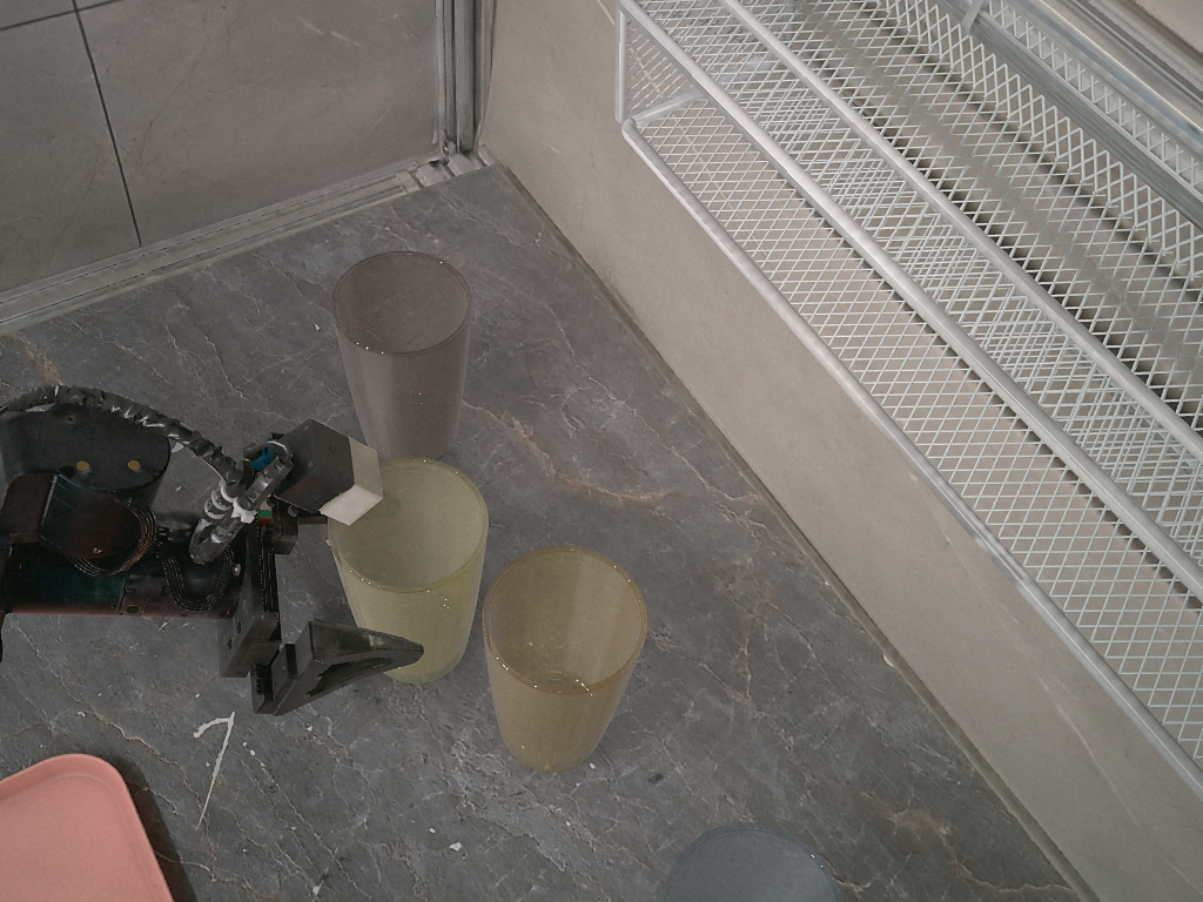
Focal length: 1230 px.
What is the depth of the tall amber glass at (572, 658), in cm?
62.7
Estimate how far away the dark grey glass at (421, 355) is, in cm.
74.8
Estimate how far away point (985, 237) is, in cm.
41.7
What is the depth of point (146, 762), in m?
0.71
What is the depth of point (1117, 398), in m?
0.53
